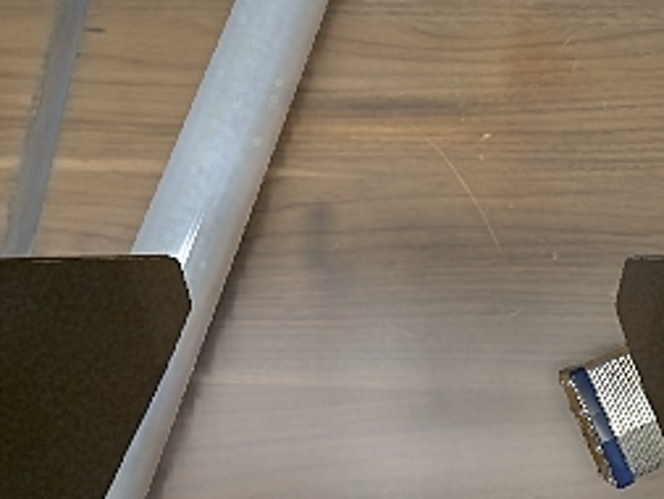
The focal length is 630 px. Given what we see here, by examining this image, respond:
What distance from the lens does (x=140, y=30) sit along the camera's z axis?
0.38 metres

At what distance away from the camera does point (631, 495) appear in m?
0.30

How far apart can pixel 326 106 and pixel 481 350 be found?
155 millimetres

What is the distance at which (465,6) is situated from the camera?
13.60 inches

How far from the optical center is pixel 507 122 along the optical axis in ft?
1.09

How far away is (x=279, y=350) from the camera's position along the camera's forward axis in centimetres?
33.5

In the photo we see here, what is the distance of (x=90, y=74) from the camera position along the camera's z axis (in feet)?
1.24

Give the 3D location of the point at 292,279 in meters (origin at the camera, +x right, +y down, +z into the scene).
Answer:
(-0.017, 0.013, 0.339)

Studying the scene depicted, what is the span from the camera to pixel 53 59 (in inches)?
15.04

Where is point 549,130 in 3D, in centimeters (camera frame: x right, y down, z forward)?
(12.1, -6.6, 32.7)

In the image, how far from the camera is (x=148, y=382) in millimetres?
102

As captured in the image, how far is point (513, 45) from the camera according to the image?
0.34 metres

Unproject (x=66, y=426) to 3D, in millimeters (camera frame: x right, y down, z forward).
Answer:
(-29, 19, 83)
